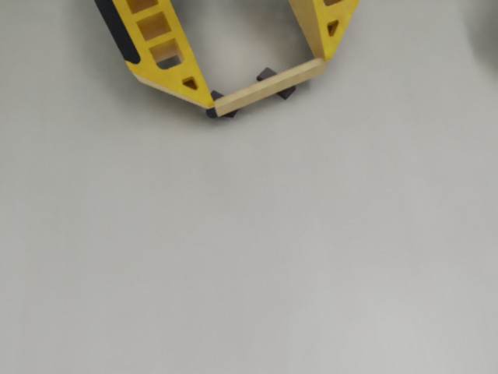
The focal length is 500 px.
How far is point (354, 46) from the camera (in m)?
0.251
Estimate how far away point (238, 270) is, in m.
0.206
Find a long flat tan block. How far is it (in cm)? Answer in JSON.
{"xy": [289, 77], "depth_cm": 21.5}
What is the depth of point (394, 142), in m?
0.229
